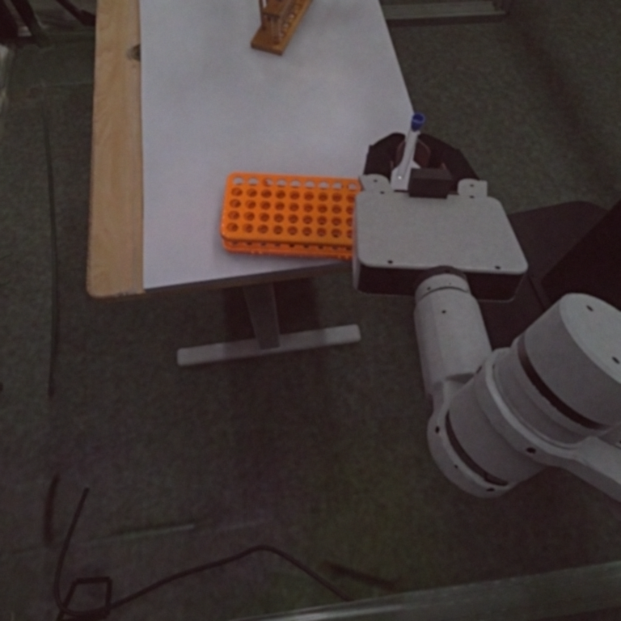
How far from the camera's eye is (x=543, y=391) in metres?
0.24

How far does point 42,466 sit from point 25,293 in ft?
1.64

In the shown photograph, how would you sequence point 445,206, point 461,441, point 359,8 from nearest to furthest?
point 461,441, point 445,206, point 359,8

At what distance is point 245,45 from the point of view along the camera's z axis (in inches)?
36.76

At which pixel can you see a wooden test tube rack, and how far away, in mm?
(267, 38), 923 mm

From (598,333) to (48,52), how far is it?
213.1cm

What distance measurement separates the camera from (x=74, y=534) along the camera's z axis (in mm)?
1106

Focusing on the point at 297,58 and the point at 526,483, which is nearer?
the point at 297,58

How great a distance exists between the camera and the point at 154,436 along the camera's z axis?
3.932 ft

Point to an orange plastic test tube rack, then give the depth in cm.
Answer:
(267,196), 77.8 cm

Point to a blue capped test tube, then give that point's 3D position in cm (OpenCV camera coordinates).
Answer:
(402, 174), at (13.0, -19.2, 66.6)

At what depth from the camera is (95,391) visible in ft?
4.08

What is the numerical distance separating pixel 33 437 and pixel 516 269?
1229 millimetres

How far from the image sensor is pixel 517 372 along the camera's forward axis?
0.826 feet

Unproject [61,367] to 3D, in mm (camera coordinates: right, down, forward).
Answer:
(-672, 153, 1269)

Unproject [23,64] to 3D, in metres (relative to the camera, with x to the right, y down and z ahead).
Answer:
(-1.058, -0.907, 1.735)

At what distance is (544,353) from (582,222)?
1.10 metres

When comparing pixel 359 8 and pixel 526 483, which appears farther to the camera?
pixel 526 483

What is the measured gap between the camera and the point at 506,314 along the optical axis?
1.06 m

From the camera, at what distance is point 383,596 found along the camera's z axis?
105.7cm
